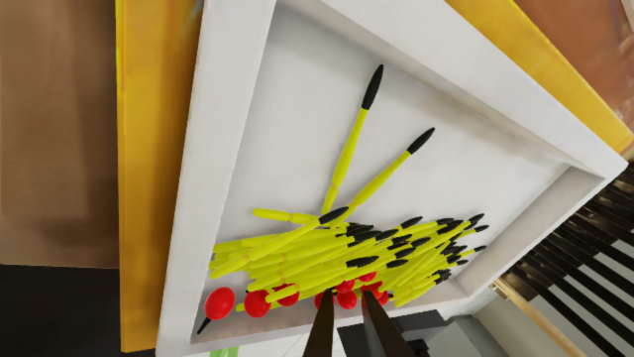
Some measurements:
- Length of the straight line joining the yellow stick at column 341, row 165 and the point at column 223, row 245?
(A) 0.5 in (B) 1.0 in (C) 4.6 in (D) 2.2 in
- (D) 2.2 in
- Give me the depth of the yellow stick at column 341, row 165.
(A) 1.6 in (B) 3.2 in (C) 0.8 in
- (B) 3.2 in
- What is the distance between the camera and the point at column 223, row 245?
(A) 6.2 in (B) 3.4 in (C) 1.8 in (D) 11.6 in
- (B) 3.4 in
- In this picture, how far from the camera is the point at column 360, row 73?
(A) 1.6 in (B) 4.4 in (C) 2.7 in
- (C) 2.7 in
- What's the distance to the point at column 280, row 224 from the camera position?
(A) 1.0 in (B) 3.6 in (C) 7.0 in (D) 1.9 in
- (B) 3.6 in
